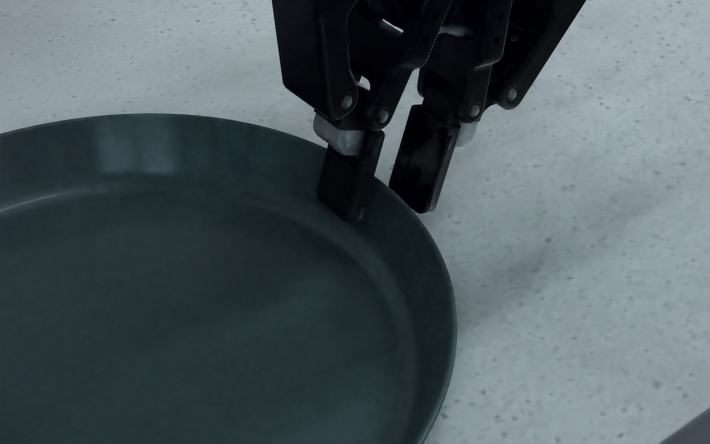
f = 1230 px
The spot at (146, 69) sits 0.61 m from the camera.
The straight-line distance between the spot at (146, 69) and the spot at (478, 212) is 0.20 m.
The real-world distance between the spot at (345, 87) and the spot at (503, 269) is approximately 0.11 m.
